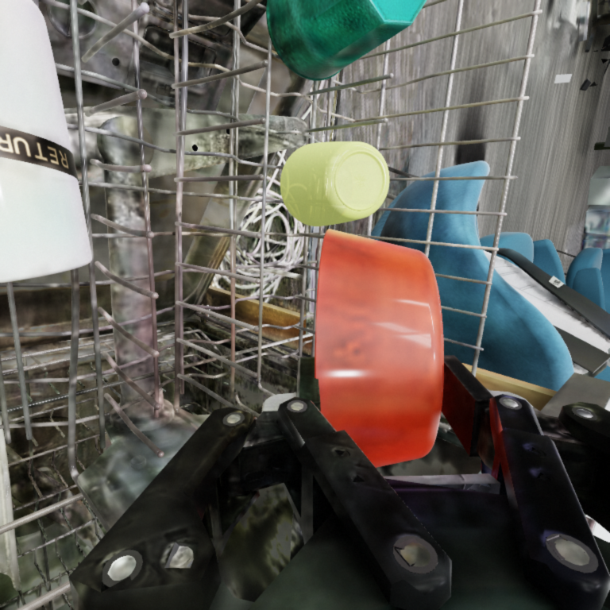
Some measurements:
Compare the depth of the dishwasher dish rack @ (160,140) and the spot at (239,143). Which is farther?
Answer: It would be the spot at (239,143).
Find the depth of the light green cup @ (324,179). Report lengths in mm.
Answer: Maybe 299 millimeters.
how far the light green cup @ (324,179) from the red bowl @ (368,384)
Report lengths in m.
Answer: Estimated: 0.198 meters.
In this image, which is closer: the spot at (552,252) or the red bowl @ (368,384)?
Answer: Closer: the red bowl @ (368,384)
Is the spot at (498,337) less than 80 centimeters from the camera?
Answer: yes
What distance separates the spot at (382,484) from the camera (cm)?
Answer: The depth is 8.0 centimeters.
